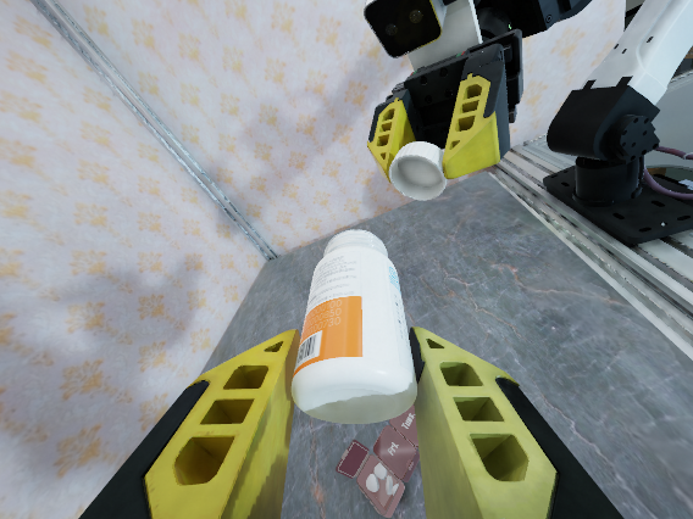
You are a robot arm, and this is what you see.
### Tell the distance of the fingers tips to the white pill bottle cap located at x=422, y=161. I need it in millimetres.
131

